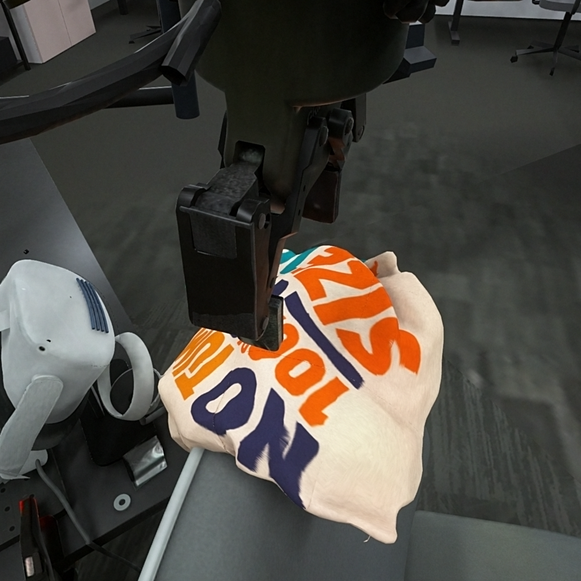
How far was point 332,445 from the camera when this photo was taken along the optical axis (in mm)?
251

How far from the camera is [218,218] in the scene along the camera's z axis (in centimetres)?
13.4

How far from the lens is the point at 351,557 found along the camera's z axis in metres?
0.348

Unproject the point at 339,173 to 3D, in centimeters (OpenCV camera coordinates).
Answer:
(2.6, -6.2, 24.8)

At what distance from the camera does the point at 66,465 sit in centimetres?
57.2

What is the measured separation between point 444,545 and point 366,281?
23.24 inches

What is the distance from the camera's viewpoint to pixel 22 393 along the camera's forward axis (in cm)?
42.5

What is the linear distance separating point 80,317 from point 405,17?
0.439 meters

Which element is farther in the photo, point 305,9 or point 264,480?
point 264,480

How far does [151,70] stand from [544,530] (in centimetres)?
85.1

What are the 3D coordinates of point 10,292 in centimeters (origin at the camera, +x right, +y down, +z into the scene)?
(-27.2, 0.2, 45.4)

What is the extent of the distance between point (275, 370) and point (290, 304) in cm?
4.8

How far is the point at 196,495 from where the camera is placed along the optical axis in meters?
0.260

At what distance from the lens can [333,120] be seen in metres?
0.185

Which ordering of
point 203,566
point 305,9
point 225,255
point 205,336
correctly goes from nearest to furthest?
1. point 305,9
2. point 225,255
3. point 203,566
4. point 205,336

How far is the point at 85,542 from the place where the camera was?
50.8cm

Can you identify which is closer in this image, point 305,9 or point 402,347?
point 305,9
